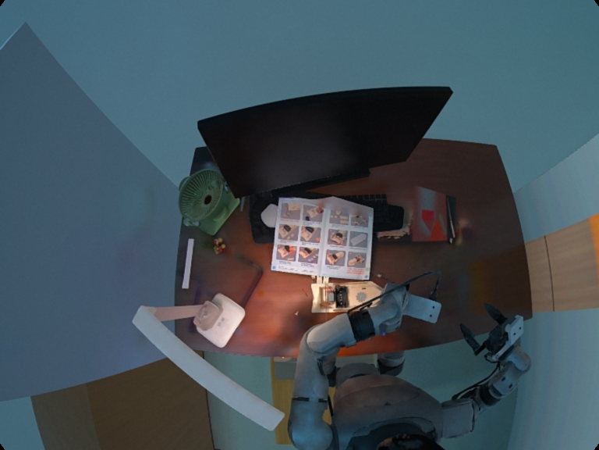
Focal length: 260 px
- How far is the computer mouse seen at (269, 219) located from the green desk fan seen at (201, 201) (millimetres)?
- I get 200 mm.
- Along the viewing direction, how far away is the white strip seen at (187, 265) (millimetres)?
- About 732 mm from the camera.
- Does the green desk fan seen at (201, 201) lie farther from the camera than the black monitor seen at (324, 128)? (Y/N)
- Y.
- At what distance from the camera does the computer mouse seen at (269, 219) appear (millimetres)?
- The depth is 727 mm.
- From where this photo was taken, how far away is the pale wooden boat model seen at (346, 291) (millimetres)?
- About 688 mm from the camera.
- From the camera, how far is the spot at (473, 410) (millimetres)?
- About 347 mm from the camera.
